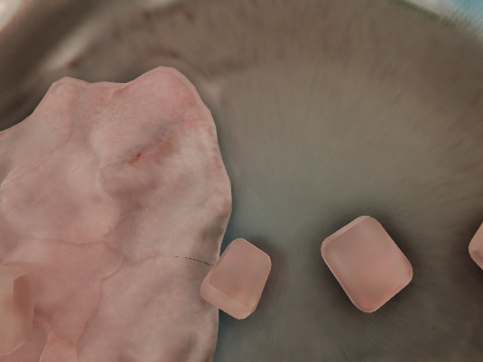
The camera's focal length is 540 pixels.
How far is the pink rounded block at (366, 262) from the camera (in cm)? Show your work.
Actual size ≈ 2.0 cm
Endpoints: (340, 228), (392, 296)
Size in pixels = sqrt((392 - 340)^2 + (296 - 228)^2) = 86 px
Depth = focal length * actual size / size in pixels = 540 * 2.0 / 86 = 12.6 cm
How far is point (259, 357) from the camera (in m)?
0.137
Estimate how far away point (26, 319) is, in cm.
11.4
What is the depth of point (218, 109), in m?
0.153
